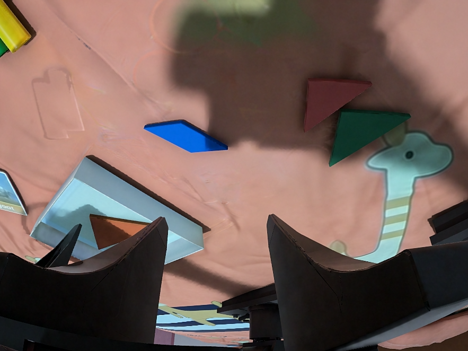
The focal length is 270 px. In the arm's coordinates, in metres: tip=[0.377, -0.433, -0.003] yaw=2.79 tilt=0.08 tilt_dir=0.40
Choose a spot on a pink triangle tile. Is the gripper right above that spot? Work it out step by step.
Pink triangle tile: at (328, 94)
Spot straight below the gripper: (222, 119)
Gap right in the picture ≈ 0.070 m
Gap up in the picture ≈ 0.030 m
Picture right, in the arm's axes = (cos(yaw), sin(yaw)) = (cos(2.79), sin(2.79)) = (-0.939, 0.344)
Picture up, in the arm's axes = (-sin(yaw), cos(yaw)) = (-0.344, -0.939)
Move = gap right × picture right + gap up × picture up = 0.070 × (-0.939, 0.344) + 0.030 × (-0.344, -0.939) = (-0.076, -0.004) m
Target = tip + move = (0.377, -0.433) + (-0.076, -0.004) = (0.301, -0.437) m
Distance to move = √((-0.076)² + (-0.004)²) = 0.076 m
Lined up (within 0.02 m)? 0.076 ≥ 0.02, so no
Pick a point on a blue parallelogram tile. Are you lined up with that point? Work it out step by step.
Blue parallelogram tile: at (196, 143)
Spot straight below the gripper: (222, 119)
Gap right in the picture ≈ -0.021 m
Gap up in the picture ≈ -0.019 m
Picture right, in the arm's axes = (cos(yaw), sin(yaw)) = (cos(2.79), sin(2.79)) = (-0.939, 0.344)
Picture up, in the arm's axes = (-sin(yaw), cos(yaw)) = (-0.344, -0.939)
Move = gap right × picture right + gap up × picture up = -0.021 × (-0.939, 0.344) + (-0.019) × (-0.344, -0.939) = (0.026, 0.011) m
Target = tip + move = (0.377, -0.433) + (0.026, 0.011) = (0.403, -0.422) m
Distance to move = √(0.026² + 0.011²) = 0.028 m
Lined up (within 0.02 m)? 0.028 ≥ 0.02, so no
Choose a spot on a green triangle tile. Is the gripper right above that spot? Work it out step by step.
Green triangle tile: at (358, 123)
Spot straight below the gripper: (222, 119)
Gap right in the picture ≈ 0.099 m
Gap up in the picture ≈ 0.009 m
Picture right, in the arm's axes = (cos(yaw), sin(yaw)) = (cos(2.79), sin(2.79)) = (-0.939, 0.344)
Picture up, in the arm's axes = (-sin(yaw), cos(yaw)) = (-0.344, -0.939)
Move = gap right × picture right + gap up × picture up = 0.099 × (-0.939, 0.344) + 0.009 × (-0.344, -0.939) = (-0.096, 0.026) m
Target = tip + move = (0.377, -0.433) + (-0.096, 0.026) = (0.281, -0.407) m
Distance to move = √((-0.096)² + 0.026²) = 0.099 m
Lined up (within 0.02 m)? 0.099 ≥ 0.02, so no
